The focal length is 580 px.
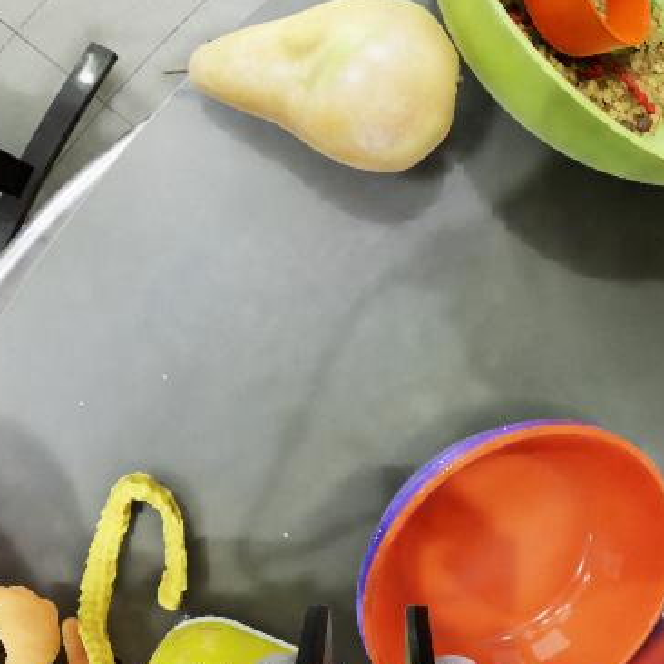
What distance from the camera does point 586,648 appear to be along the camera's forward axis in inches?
8.94

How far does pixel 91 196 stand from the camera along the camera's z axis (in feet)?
0.75

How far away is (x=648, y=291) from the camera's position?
25.7 cm

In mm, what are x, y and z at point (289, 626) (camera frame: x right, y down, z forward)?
(-22, 138, 248)

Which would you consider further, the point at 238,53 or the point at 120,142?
the point at 120,142

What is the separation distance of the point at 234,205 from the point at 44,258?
0.09m

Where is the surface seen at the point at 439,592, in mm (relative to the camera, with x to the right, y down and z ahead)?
(48, 119, 244)

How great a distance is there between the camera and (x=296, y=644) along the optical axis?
24.8 cm

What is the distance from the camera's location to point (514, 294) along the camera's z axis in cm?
25.0

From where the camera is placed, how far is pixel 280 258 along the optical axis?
0.24 m

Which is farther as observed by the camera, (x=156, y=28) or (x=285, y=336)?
(x=156, y=28)

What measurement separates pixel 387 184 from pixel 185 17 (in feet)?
3.41

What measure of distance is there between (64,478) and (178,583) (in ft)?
0.23

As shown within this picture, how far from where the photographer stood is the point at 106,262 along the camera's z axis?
0.23 m

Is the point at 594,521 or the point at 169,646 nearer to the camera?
the point at 169,646

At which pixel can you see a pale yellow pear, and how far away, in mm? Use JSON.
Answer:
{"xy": [332, 82], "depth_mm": 177}

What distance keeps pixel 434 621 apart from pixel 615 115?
0.823 feet

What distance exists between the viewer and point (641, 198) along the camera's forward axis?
254mm

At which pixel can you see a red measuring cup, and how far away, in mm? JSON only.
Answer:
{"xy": [583, 26], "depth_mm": 203}
